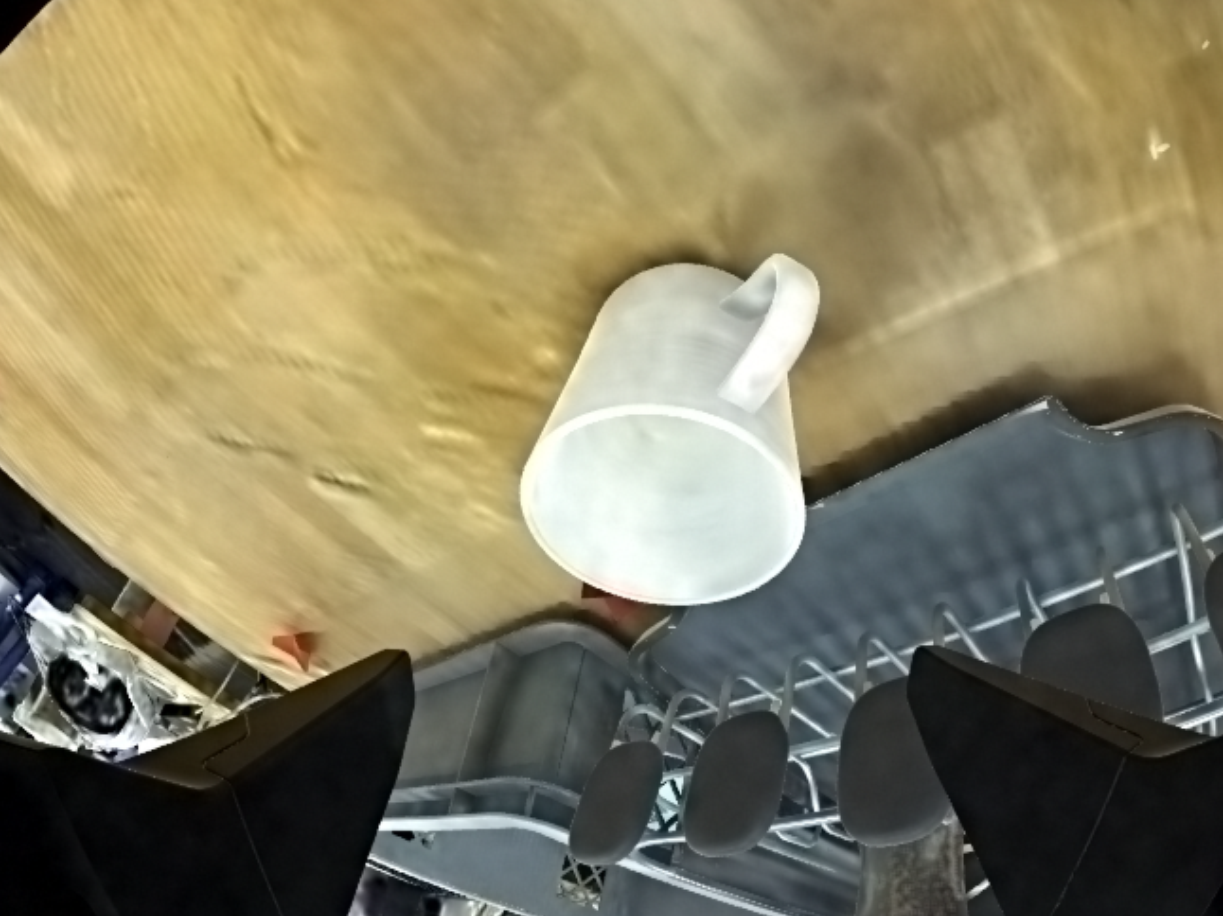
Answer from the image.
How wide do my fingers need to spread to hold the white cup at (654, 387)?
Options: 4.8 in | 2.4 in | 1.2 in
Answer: 2.4 in
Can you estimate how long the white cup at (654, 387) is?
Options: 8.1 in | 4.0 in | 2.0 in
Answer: 4.0 in
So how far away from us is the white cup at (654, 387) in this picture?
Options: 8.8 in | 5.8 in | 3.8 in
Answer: 5.8 in
